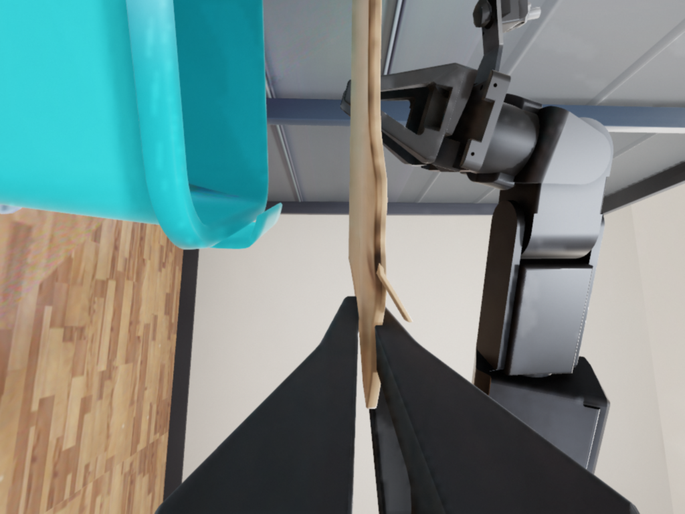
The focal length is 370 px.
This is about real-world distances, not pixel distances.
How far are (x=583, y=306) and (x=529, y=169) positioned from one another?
129 millimetres

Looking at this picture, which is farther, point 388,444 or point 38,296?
point 38,296

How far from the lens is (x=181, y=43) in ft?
0.698

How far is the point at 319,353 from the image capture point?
0.223 feet

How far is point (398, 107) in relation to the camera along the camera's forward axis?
1.026 m

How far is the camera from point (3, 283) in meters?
1.003

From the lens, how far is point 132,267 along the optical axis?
5.363 feet

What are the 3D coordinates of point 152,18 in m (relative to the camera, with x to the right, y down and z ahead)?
(-0.048, -0.061, 0.094)

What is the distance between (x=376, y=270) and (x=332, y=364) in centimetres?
2.4

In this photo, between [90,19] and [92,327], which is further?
[92,327]

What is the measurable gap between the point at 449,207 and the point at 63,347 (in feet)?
5.722

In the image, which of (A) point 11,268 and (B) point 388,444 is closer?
(B) point 388,444

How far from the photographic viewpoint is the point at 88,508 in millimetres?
1357

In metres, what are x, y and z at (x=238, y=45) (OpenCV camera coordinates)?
(-0.061, -0.125, 0.216)

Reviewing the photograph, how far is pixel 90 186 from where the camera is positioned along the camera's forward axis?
0.113 meters

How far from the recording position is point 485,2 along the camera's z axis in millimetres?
268

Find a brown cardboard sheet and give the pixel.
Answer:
[366,131]
